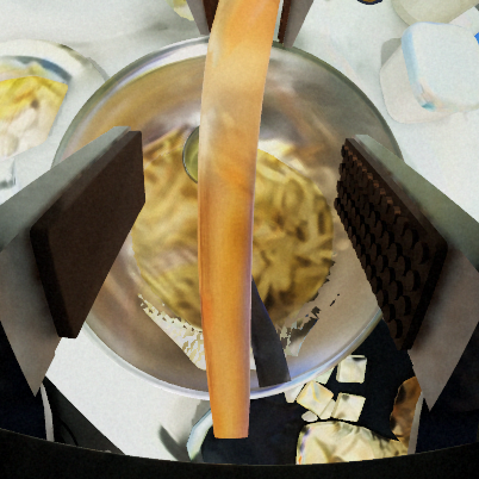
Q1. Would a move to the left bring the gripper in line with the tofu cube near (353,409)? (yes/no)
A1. no

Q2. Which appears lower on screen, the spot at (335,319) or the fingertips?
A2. the spot at (335,319)

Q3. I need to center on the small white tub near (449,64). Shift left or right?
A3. right

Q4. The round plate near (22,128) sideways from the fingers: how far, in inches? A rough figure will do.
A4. 7 in left

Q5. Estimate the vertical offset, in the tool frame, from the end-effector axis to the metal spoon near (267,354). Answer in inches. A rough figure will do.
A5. 5 in down

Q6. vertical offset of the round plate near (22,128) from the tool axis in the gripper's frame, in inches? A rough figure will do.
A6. 1 in down

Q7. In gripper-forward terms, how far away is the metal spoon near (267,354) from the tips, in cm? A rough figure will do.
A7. 5 cm

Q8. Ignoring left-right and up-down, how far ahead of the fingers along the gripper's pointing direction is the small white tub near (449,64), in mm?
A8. 196 mm

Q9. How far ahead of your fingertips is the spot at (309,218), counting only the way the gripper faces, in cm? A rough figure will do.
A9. 16 cm

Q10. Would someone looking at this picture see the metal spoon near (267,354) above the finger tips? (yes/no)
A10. no

